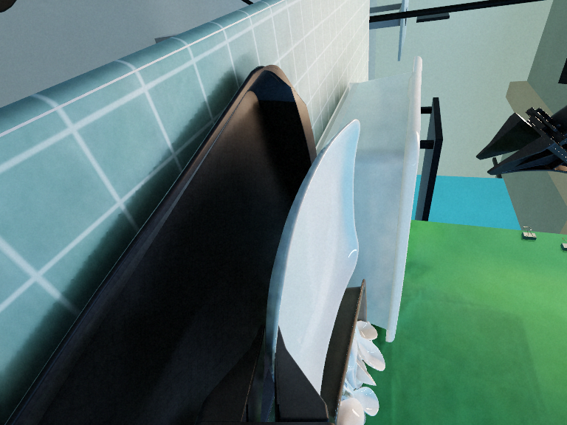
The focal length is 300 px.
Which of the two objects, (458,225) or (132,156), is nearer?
(132,156)

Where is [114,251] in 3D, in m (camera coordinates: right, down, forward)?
(-0.087, 0.020, 0.153)

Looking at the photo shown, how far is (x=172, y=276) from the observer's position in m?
0.19

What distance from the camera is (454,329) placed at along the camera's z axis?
71.9 cm

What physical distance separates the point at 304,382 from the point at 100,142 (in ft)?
0.50

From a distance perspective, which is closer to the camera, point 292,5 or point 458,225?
point 292,5

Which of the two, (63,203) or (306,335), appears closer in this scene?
(63,203)

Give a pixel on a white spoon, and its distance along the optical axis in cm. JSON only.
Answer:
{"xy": [374, 356], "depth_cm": 54.6}

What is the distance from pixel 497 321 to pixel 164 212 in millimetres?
847

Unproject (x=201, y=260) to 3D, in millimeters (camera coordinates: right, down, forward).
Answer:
(-59, 34, 215)

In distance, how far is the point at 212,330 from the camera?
9.37 inches

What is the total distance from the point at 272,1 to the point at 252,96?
4.53 inches

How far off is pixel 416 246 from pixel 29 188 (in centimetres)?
98.3

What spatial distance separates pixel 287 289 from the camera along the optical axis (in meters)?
0.23

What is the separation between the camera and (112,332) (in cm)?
15.1

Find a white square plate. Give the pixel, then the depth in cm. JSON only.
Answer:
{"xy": [303, 285], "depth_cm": 27.4}

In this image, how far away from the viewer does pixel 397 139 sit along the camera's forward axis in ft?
1.41

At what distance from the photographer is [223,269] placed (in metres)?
0.24

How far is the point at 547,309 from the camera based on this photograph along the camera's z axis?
0.72 meters
